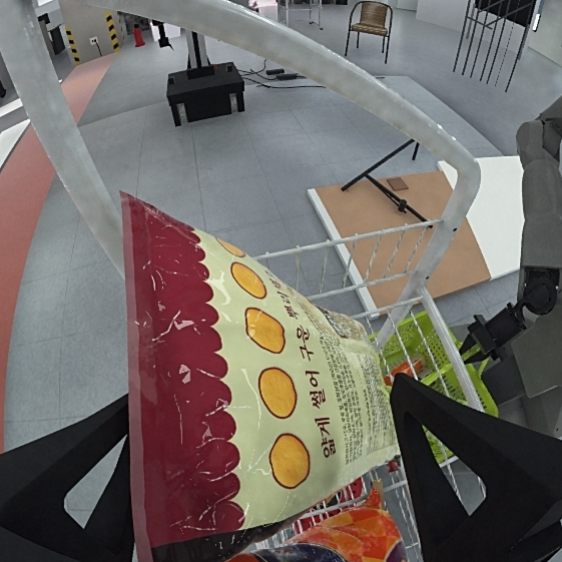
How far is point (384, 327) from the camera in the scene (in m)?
0.428

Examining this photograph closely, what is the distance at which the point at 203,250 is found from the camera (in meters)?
0.140

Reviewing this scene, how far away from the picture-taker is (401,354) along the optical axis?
0.890 m

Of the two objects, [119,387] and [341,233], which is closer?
[119,387]

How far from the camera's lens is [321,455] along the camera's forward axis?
0.114 m

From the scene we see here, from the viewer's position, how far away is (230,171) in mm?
1837

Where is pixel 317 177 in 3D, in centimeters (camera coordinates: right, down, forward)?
(21.1, -59.8, 179.1)

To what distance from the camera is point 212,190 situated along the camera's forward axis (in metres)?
1.744

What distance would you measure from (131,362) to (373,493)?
0.223 metres

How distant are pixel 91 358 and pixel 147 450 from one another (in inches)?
55.07

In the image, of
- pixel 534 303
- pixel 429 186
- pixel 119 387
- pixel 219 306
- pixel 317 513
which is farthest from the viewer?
pixel 429 186

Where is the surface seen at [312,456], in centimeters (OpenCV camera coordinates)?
(1.2, 6.7, 11.1)

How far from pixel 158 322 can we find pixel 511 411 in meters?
1.145

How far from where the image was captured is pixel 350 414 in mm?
139

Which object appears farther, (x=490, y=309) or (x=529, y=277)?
(x=490, y=309)

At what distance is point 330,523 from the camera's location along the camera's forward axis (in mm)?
170

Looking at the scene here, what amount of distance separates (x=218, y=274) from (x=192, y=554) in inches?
4.20
